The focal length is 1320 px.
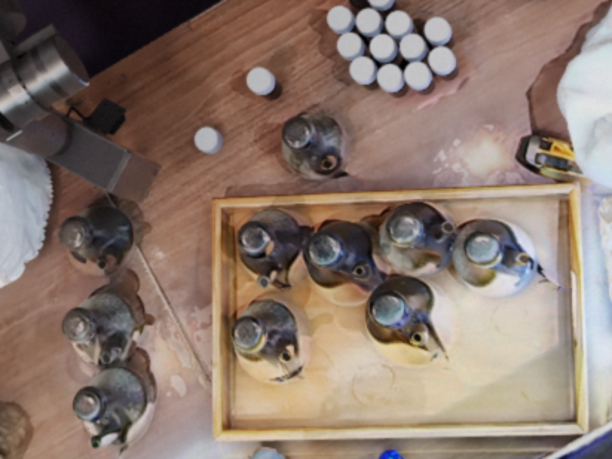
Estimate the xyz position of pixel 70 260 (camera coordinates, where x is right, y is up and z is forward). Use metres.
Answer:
(-0.247, -0.033, 1.433)

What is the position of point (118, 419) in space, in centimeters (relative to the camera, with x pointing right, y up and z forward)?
(-19.1, -19.5, 138.6)

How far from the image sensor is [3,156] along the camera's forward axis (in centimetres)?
138.4

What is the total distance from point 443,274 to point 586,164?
20.6 cm

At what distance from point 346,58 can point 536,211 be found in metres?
0.251

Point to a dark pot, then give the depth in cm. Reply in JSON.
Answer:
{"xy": [106, 415], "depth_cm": 137.2}

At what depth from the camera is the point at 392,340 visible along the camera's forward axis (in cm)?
132.0

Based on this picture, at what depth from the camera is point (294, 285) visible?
1385 millimetres

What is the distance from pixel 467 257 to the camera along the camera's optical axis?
1.255 meters

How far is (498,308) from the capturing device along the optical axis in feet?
4.368

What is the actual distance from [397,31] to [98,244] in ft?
1.237

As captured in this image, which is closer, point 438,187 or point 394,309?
point 394,309

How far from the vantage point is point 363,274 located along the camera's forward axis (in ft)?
4.214

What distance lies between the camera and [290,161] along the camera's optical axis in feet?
4.531

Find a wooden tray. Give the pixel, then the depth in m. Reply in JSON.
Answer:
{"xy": [526, 392], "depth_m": 1.316}

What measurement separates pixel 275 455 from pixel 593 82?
1.629ft

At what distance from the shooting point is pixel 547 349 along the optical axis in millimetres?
1315
